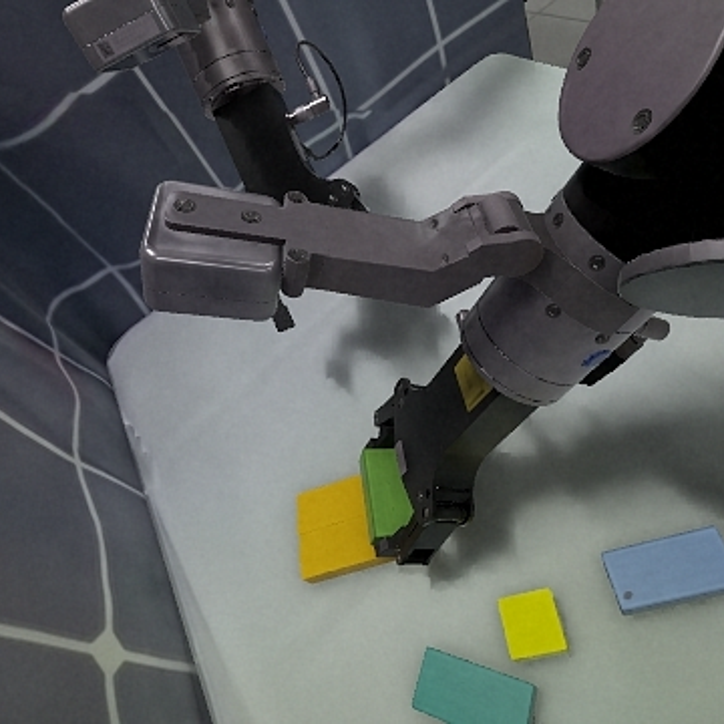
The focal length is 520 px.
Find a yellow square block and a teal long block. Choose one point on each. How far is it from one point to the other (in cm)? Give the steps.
Yellow square block: at (541, 632), depth ≈ 27.6 cm
Teal long block: at (469, 684), depth ≈ 27.5 cm
Difference across the image ≈ 4.7 cm
Depth difference = 27.6 − 27.5 = 0.1 cm
Distance = √(difference across the image² + depth difference²) = √(4.7² + 0.1²) = 4.7 cm
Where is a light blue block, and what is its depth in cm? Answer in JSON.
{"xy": [680, 566], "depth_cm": 27.0}
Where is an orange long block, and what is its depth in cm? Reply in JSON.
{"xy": [314, 507], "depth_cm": 37.0}
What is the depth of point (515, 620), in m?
0.284
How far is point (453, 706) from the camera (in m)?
0.273
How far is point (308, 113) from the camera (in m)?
0.338
